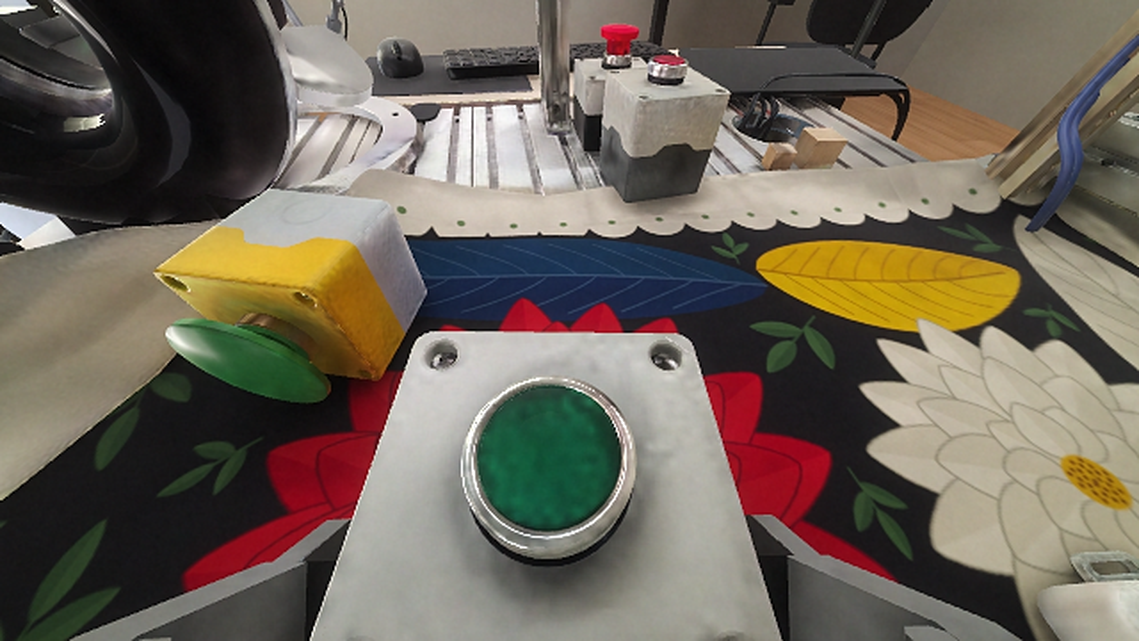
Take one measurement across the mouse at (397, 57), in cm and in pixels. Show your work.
Actual span ≈ 6.0 cm
Edge pixels: (377, 57), (421, 57)
Span in pixels = 421 - 377 = 44 px
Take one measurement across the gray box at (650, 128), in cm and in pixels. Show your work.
Actual span ≈ 9.8 cm
Edge pixels: (601, 125), (716, 134)
Span in pixels = sqrt((716 - 601)^2 + (134 - 125)^2) = 115 px
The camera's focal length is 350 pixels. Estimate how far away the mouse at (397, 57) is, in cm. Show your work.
Distance = focal length * actual span / span in pixels = 350 * 6.0 / 44 = 47.7 cm
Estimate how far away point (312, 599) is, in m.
0.061
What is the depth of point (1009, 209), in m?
0.294
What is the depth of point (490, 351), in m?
0.083
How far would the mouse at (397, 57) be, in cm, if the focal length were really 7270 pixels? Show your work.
Distance = focal length * actual span / span in pixels = 7270 * 6.0 / 44 = 991.4 cm
